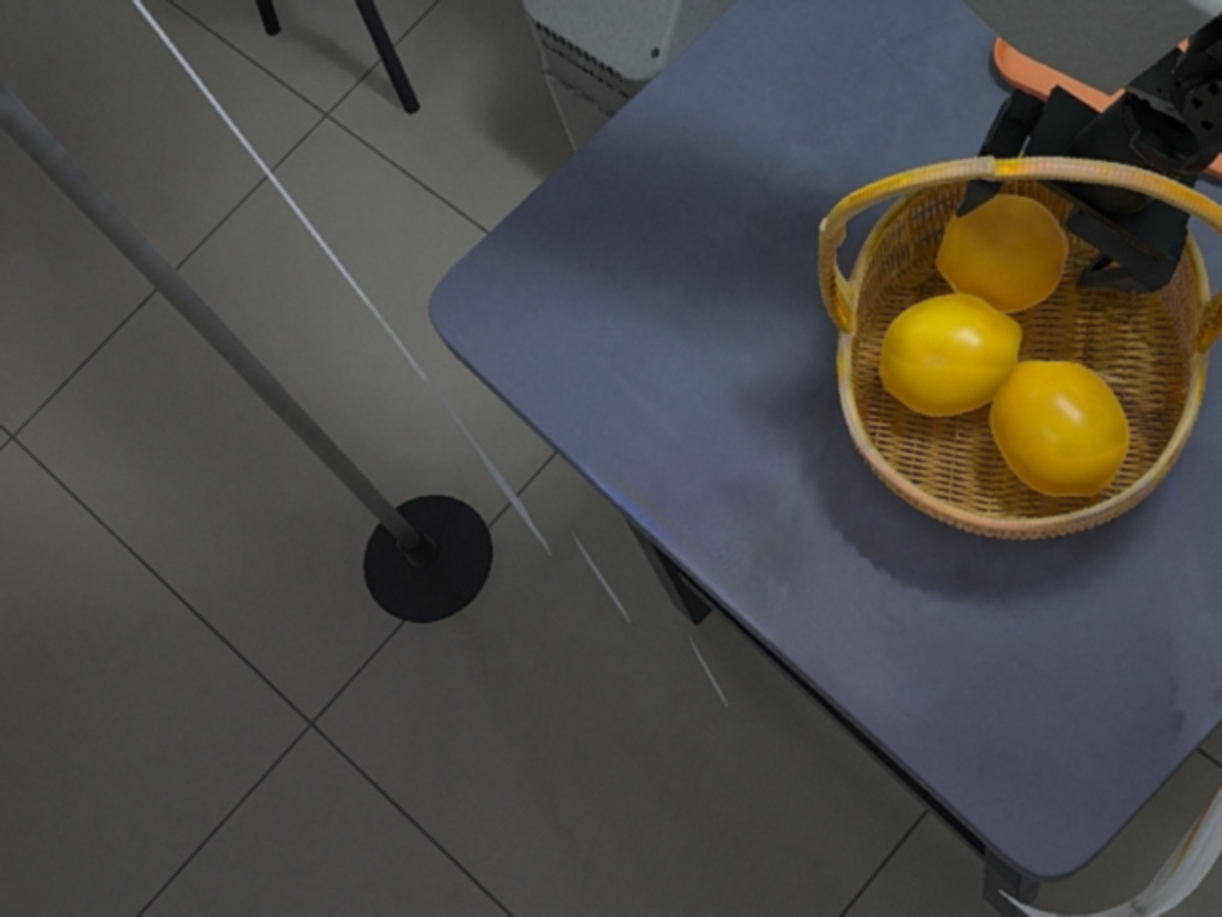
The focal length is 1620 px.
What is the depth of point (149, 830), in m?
1.88
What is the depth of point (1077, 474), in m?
0.98
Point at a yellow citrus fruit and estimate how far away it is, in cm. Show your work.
Pixel: (1083, 449)
Edge pixels: (991, 428), (1128, 428)
Span in the image = 1128 - 991 = 137 px
Actual span ≈ 8.1 cm
Distance = focal length × actual span / span in the image = 1620 × 8.1 / 137 = 95.8 cm
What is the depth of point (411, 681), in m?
1.88
